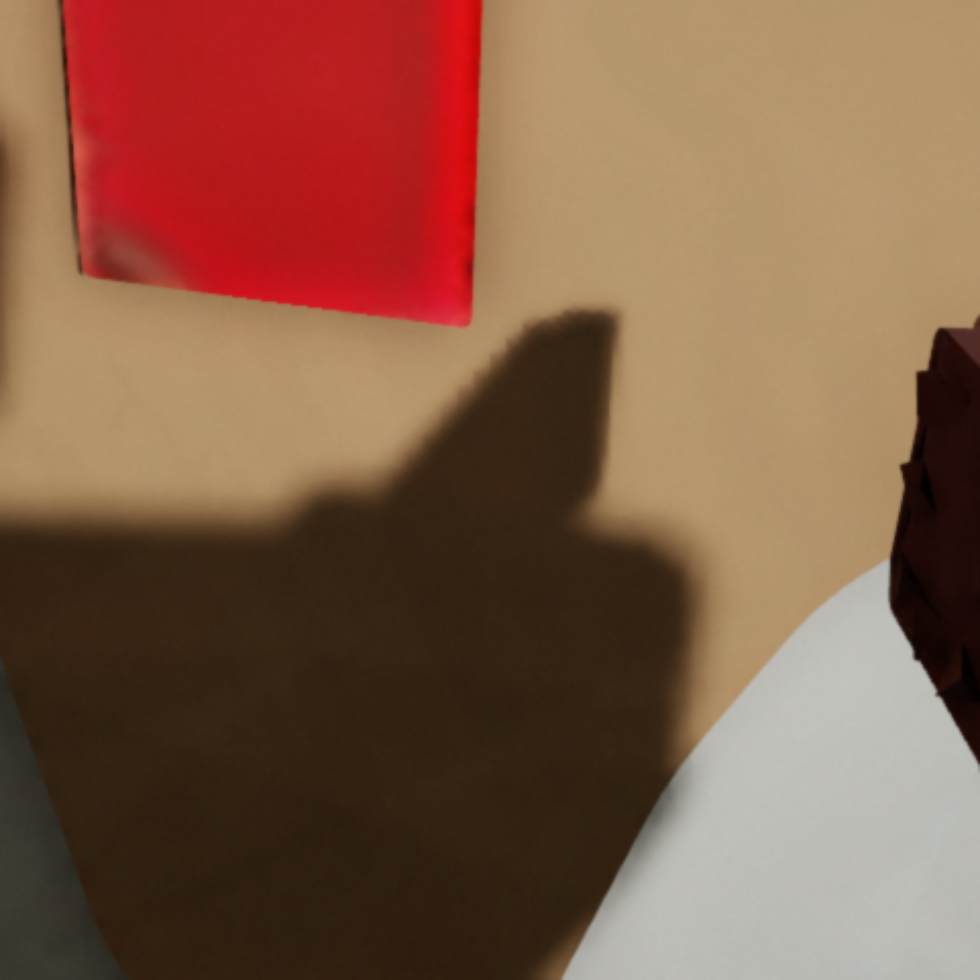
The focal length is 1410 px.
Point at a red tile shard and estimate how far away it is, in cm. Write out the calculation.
Position in the image: (333, 161)
Endpoints: (63, 2), (482, 2)
Size in the image = 482 - 63 = 419 px
True size ~ 3.2 cm
Depth = focal length * true size / size in the image = 1410 * 3.2 / 419 = 10.8 cm
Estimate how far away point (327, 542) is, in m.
0.13
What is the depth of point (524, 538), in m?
0.14
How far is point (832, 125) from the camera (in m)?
0.12
